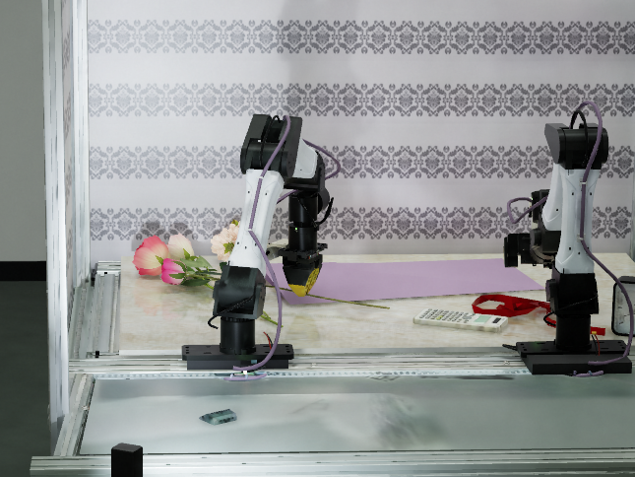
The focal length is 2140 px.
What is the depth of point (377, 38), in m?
4.543
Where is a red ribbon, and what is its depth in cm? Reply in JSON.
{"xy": [507, 309], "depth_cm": 417.6}
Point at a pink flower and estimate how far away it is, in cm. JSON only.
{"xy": [149, 256], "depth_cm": 440.7}
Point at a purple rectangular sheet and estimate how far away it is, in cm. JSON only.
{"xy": [482, 270], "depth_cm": 451.5}
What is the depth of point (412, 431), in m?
3.507
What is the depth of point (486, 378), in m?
3.791
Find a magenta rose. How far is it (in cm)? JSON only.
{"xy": [170, 270], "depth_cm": 430.8}
